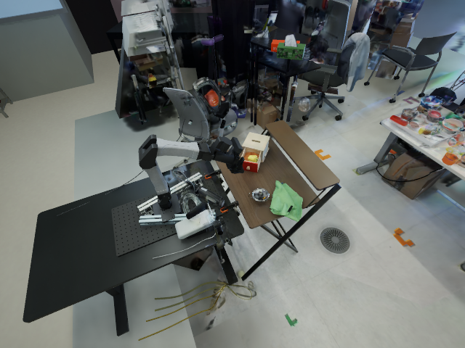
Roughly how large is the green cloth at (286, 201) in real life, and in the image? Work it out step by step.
True size ≈ 17.1 cm
Edge pixels: (272, 196), (301, 206)
Size in pixels = √((301 - 272)² + (206 - 196)²) = 31 px
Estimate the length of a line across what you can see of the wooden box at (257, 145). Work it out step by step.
True size ≈ 17.4 cm
Edge pixels: (245, 139), (267, 150)
Size in pixels = √((267 - 245)² + (150 - 139)²) = 25 px
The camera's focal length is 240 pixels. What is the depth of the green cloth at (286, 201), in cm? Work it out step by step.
Depth = focal length · true size / size in pixels = 240 · 17.1 / 31 = 132.4 cm
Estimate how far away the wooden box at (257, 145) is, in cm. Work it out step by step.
Depth = focal length · true size / size in pixels = 240 · 17.4 / 25 = 167.0 cm
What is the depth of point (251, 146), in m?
1.560
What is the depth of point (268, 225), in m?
2.089
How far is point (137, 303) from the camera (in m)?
1.728
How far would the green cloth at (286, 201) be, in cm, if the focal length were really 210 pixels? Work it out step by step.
Depth = focal length · true size / size in pixels = 210 · 17.1 / 31 = 115.8 cm
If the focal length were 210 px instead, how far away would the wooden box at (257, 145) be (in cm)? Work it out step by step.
Depth = focal length · true size / size in pixels = 210 · 17.4 / 25 = 146.2 cm
